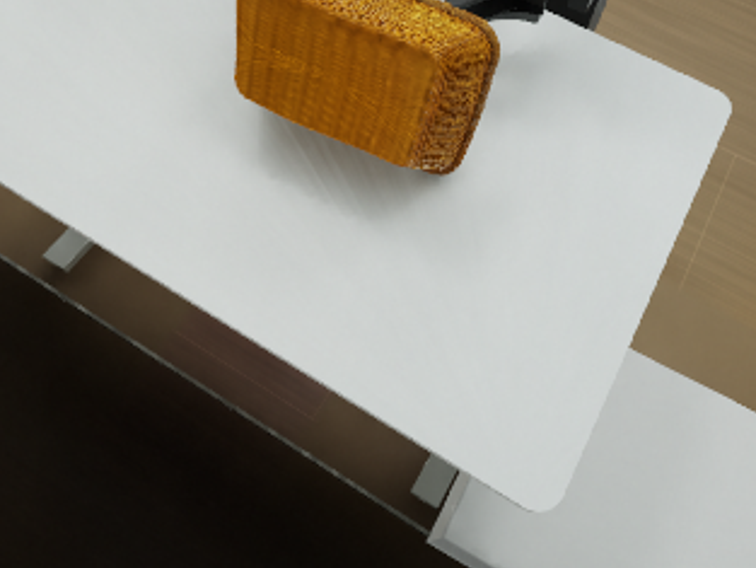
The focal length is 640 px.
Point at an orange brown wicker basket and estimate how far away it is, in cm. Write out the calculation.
Location: (351, 56)
Edge pixels: (237, 5), (482, 110)
Apparent size = sqrt((482 - 237)^2 + (110 - 5)^2) = 267 px
Actual size: about 27.8 cm
Depth = focal length * actual size / apparent size = 640 * 27.8 / 267 = 66.6 cm
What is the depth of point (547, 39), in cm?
89.2
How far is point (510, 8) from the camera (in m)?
0.780
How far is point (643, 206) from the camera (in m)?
0.776
